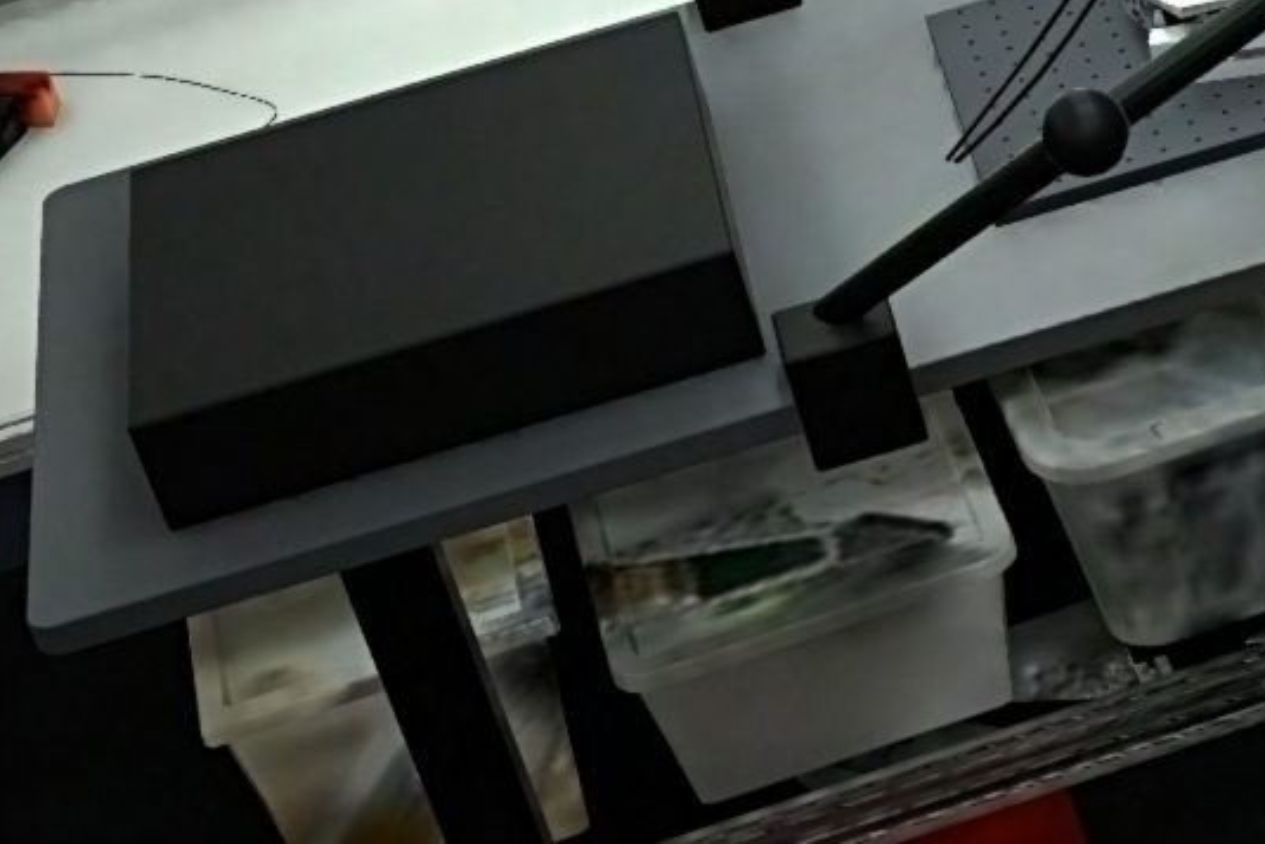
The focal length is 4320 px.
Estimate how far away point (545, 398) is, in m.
2.921
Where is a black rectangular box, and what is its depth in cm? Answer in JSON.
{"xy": [322, 232], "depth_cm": 303.4}
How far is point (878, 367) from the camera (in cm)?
287.2
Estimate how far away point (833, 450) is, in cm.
289.7
